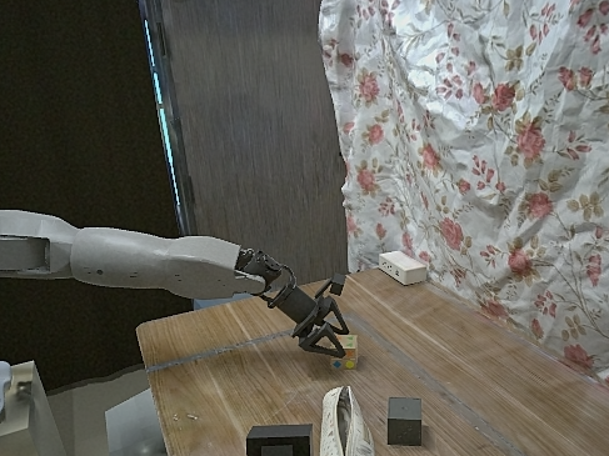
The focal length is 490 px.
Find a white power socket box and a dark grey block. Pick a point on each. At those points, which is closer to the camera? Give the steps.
White power socket box: pixel (402, 269), depth ≈ 130.4 cm
Dark grey block: pixel (408, 435), depth ≈ 76.2 cm
Comparison: 76.2 < 130.4
Closer: dark grey block
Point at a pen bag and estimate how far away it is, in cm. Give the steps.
Pixel: (347, 429)
Opposite edges: (321, 439), (373, 439)
Size in the image = 373 - 321 = 52 px
True size ≈ 8.3 cm
Distance = focal length × true size / size in the image = 490 × 8.3 / 52 = 78.2 cm
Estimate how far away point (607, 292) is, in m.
0.84
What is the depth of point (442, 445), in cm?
76.9
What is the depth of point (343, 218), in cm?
284.2
